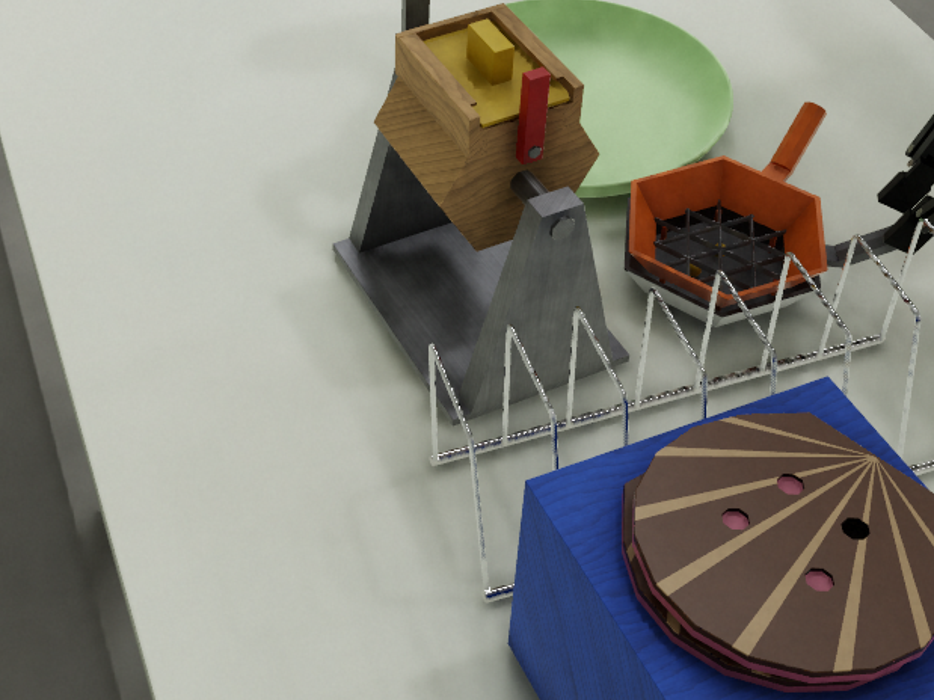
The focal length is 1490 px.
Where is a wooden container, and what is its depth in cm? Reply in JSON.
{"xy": [424, 227], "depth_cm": 84.9}
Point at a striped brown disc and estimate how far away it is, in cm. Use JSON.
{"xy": [898, 583], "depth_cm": 52.5}
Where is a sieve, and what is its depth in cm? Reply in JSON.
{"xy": [709, 175], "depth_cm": 84.1}
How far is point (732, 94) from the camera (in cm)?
90.3
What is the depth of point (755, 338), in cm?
79.1
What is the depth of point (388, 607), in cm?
67.8
